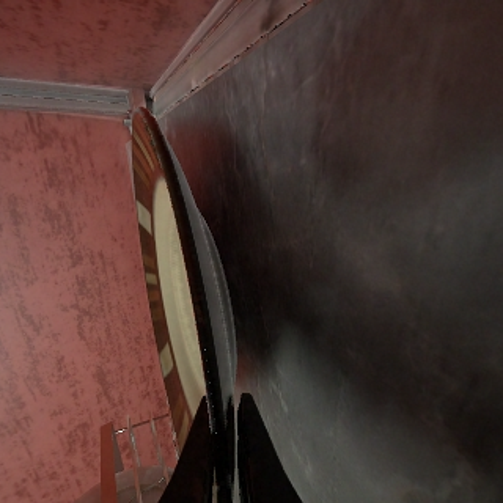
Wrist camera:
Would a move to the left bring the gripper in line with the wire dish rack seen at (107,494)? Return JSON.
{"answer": true}

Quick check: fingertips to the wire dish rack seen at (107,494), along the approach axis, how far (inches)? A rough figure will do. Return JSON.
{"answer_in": 3}

